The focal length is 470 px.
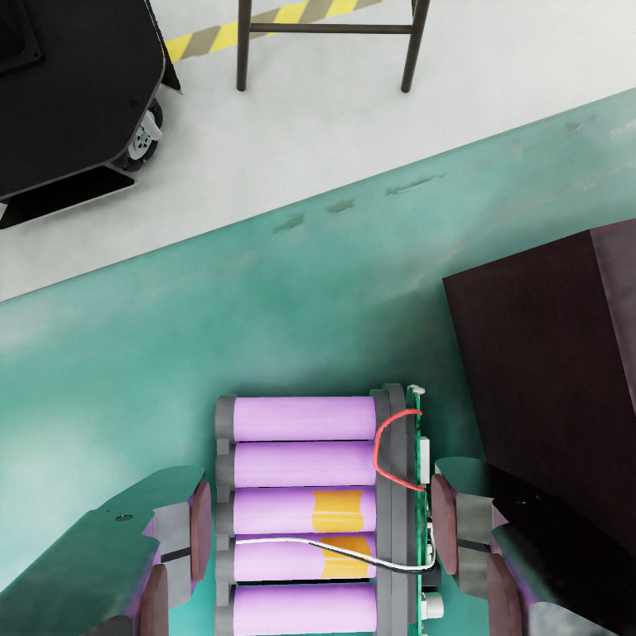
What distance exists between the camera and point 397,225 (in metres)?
0.228

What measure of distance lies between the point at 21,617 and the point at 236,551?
12.1 cm

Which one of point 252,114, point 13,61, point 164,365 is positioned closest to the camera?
point 164,365

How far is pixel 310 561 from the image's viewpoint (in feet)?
0.663

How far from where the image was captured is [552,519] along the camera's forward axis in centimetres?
13.0

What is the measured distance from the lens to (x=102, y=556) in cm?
11.6

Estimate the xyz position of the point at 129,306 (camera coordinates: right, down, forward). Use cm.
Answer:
(-8.8, -0.5, 22.1)

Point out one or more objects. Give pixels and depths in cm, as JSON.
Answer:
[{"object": "purple battery pack", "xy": [340, 530], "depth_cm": 20.6}]

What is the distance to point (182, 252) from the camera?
8.76 inches

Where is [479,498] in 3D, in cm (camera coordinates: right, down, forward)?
(5.3, 5.9, 15.4)

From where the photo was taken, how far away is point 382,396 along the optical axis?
0.207m

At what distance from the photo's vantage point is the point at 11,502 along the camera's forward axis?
0.216 m

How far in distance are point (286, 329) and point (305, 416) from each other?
0.043m

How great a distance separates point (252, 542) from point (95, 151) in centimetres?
70.1

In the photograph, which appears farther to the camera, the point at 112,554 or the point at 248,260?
the point at 248,260

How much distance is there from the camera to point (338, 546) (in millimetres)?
205

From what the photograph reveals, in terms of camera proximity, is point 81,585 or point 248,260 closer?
point 81,585

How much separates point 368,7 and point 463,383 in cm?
103.8
